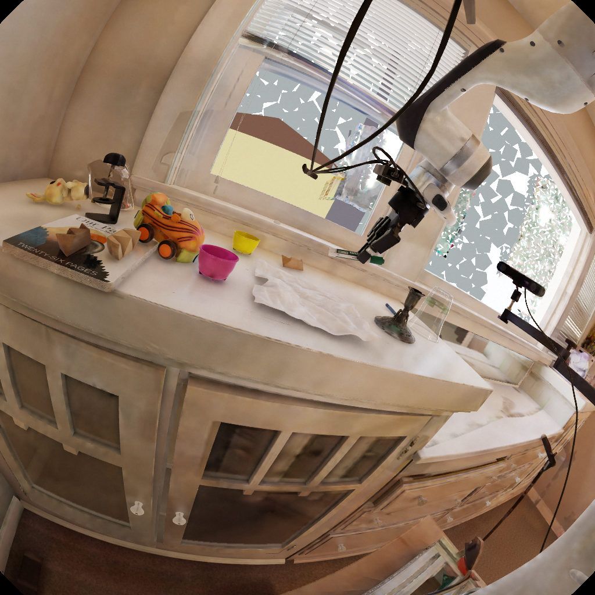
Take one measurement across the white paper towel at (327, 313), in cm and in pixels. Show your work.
Physical size ~ 18.9 cm
Opposite edges: (264, 283), (378, 338)
Apparent size = sqrt((378 - 264)**2 + (338 - 283)**2) = 127 px
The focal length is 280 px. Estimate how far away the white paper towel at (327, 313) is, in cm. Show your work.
Depth = focal length * physical size / apparent size = 280 * 18.9 / 127 = 41.7 cm
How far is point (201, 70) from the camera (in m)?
0.492
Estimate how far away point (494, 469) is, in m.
0.696
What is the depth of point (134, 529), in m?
0.507
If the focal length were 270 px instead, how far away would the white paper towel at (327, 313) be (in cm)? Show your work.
Depth = focal length * physical size / apparent size = 270 * 18.9 / 127 = 40.2 cm
